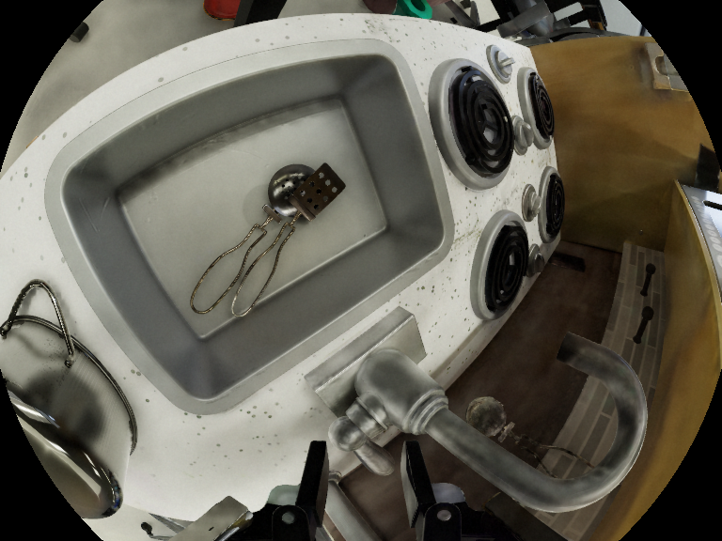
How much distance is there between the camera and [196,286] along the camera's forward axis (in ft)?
0.557

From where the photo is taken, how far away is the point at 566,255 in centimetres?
38.0

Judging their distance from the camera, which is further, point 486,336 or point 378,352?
point 486,336

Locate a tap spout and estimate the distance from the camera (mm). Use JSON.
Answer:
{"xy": [538, 491], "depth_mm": 67}

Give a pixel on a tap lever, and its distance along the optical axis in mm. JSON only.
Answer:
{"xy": [344, 435], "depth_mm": 135}

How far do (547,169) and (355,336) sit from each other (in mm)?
390

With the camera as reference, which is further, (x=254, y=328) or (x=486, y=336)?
(x=486, y=336)

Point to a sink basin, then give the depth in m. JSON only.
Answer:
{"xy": [114, 208], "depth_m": 0.117}

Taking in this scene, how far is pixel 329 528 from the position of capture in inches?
6.60

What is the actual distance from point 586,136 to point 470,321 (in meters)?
0.386

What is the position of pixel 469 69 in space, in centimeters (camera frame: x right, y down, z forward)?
(9.7, -18.0, 16.6)

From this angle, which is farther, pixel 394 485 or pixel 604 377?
pixel 394 485

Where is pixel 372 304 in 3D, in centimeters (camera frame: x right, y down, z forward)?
(0.8, 2.4, 18.1)

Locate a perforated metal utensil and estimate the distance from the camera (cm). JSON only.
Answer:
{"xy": [300, 205], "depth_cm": 19.1}

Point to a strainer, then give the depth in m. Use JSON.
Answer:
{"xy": [278, 198], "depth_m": 0.193}

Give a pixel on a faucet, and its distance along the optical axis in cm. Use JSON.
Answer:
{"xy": [345, 379], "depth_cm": 16.4}

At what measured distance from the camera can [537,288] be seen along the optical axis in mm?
353

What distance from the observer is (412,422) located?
12.7 cm

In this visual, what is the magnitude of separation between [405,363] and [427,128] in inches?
6.74

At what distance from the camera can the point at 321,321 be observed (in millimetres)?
169

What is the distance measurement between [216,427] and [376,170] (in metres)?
0.249

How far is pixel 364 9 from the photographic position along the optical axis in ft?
1.988

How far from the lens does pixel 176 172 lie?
14.5cm
